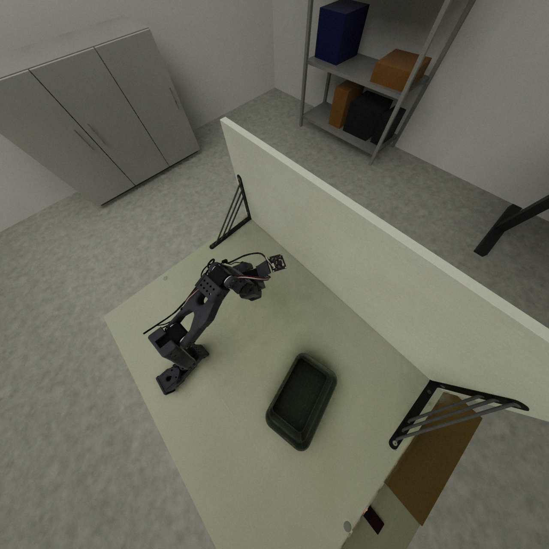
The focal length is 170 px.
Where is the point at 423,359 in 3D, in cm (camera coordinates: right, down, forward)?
(34.0, 19.3, 39.2)

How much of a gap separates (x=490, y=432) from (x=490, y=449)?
8.1cm

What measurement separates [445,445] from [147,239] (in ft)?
6.772

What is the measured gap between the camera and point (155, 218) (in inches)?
64.57

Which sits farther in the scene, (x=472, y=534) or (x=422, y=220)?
(x=422, y=220)

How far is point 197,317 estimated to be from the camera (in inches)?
11.90

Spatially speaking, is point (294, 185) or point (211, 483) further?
point (211, 483)

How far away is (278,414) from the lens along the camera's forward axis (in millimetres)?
416

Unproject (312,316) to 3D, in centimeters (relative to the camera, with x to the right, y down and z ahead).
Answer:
(11.0, 12.3, 50.3)

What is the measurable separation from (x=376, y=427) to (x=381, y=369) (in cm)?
12.7

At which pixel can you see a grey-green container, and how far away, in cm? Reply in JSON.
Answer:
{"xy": [291, 412], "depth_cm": 41.6}

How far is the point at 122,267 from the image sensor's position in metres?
1.450

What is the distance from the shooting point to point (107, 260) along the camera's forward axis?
4.876 feet

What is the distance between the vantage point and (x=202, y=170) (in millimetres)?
1877

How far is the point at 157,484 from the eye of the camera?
3.032 ft

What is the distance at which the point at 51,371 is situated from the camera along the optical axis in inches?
45.83

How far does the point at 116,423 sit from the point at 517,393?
168.8 cm
